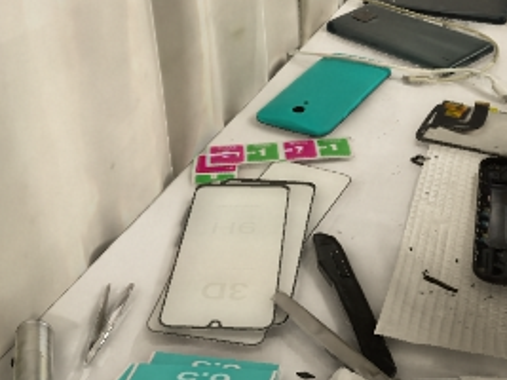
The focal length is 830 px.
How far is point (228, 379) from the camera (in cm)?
46.1
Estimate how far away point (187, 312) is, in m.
0.507
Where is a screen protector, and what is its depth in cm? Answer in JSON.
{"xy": [226, 337], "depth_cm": 49.3}
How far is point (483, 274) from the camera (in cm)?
51.2
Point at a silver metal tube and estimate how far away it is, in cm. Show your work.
Location: (35, 377)
Edges: (11, 360), (54, 360)
Size in pixels = 54 - 11 = 43 px
True size: about 2.4 cm
Depth = focal length * true size / size in pixels = 830 * 2.4 / 43 = 46.3 cm
